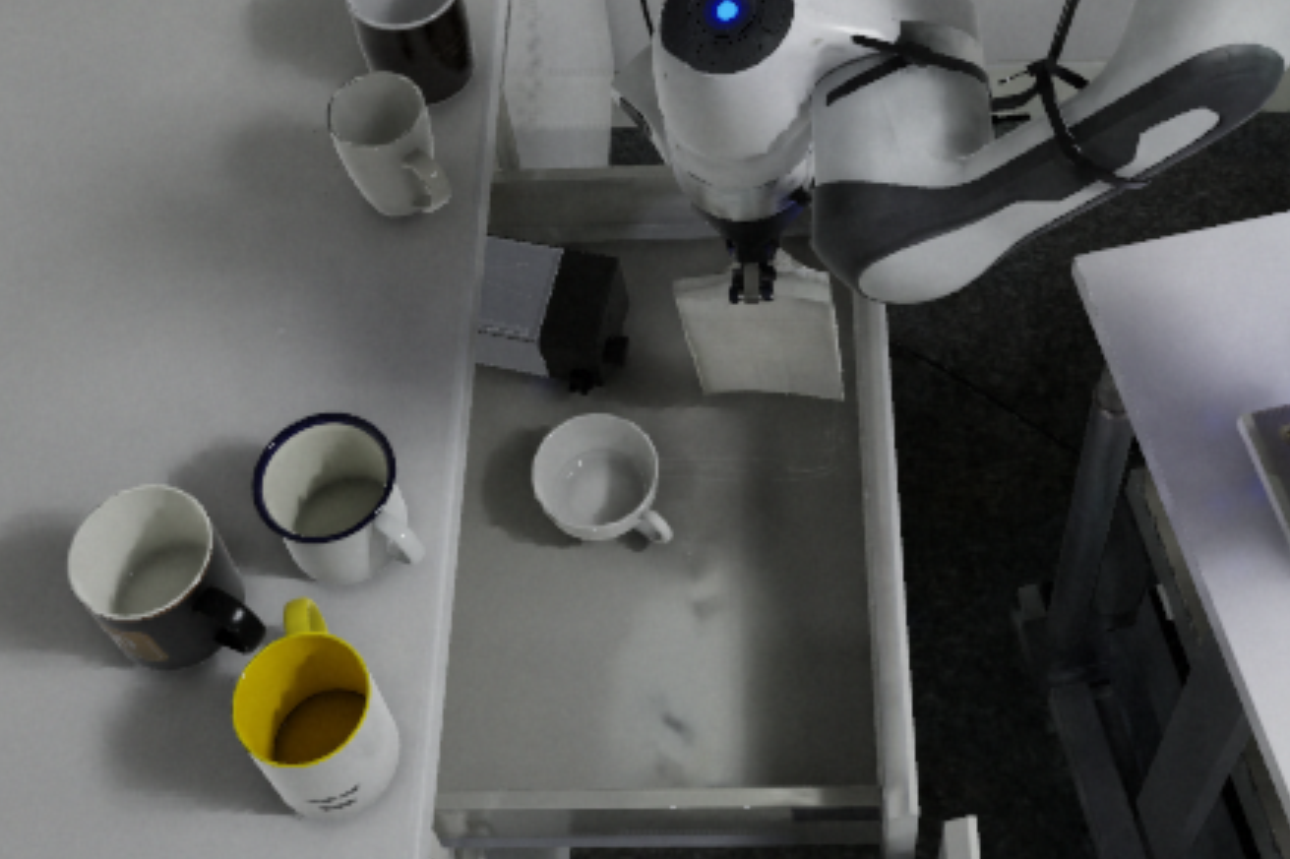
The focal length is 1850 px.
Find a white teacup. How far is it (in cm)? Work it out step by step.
Pixel: (615, 473)
Edges: (602, 413), (602, 540)
Size in the image = 540 - 413 = 127 px
Physical size ≈ 10.3 cm
Depth = focal length × physical size / size in the image = 1850 × 10.3 / 127 = 150.0 cm
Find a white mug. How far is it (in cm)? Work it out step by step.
Pixel: (311, 674)
Edges: (254, 759), (369, 673)
Size in the image = √((369 - 254)² + (759 - 673)²) = 144 px
Physical size ≈ 8.9 cm
Depth = focal length × physical size / size in the image = 1850 × 8.9 / 144 = 114.3 cm
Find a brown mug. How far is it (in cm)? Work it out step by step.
Pixel: (417, 4)
Edges: (357, 31), (465, 8)
Size in the image = √((465 - 357)² + (31 - 8)²) = 110 px
Physical size ≈ 8.3 cm
Depth = focal length × physical size / size in the image = 1850 × 8.3 / 110 = 139.6 cm
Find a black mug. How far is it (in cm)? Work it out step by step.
Pixel: (122, 547)
Edges: (113, 496), (196, 663)
Size in the image = √((196 - 113)² + (663 - 496)²) = 186 px
Physical size ≈ 12.1 cm
Depth = focal length × physical size / size in the image = 1850 × 12.1 / 186 = 120.3 cm
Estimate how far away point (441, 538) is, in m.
1.234
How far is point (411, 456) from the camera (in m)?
1.273
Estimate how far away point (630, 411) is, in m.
1.510
